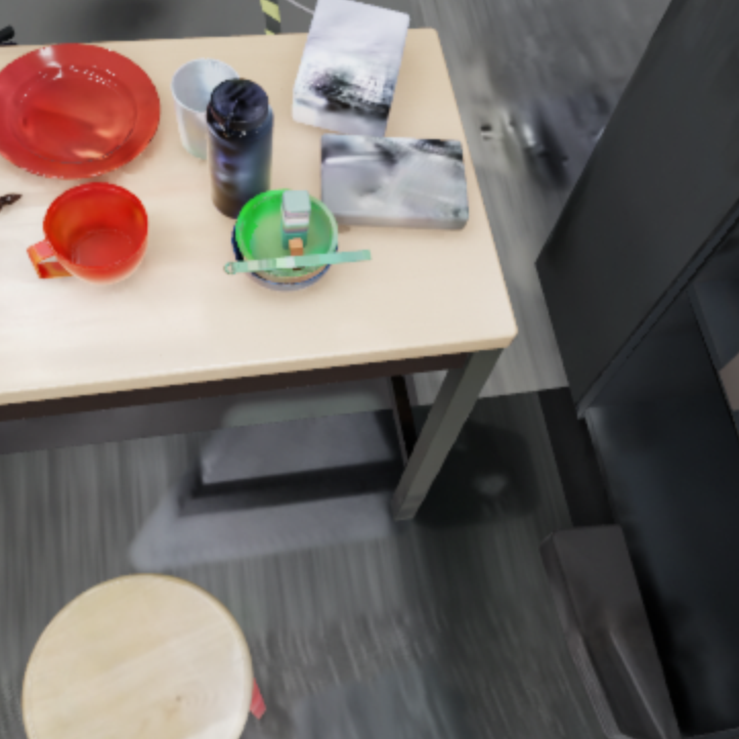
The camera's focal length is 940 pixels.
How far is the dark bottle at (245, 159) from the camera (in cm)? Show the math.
Physical size ≈ 8.8 cm
Edge pixels: (207, 159), (272, 159)
Size in pixels = 272 − 207 = 65 px
Distance = focal length × physical size / size in pixels = 940 × 8.8 / 65 = 127.3 cm
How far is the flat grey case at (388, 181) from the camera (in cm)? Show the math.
Physical size ≈ 22.1 cm
Edge pixels: (319, 179), (466, 185)
Size in pixels = √((466 − 319)² + (185 − 179)²) = 147 px
Distance = focal length × physical size / size in pixels = 940 × 22.1 / 147 = 141.3 cm
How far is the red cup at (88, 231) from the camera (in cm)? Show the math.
Physical size ≈ 14.4 cm
Edge pixels: (43, 226), (149, 239)
Size in pixels = √((149 − 43)² + (239 − 226)²) = 107 px
Distance = focal length × physical size / size in pixels = 940 × 14.4 / 107 = 126.5 cm
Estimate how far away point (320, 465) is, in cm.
229.0
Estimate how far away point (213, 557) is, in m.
2.16
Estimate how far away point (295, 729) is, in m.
2.03
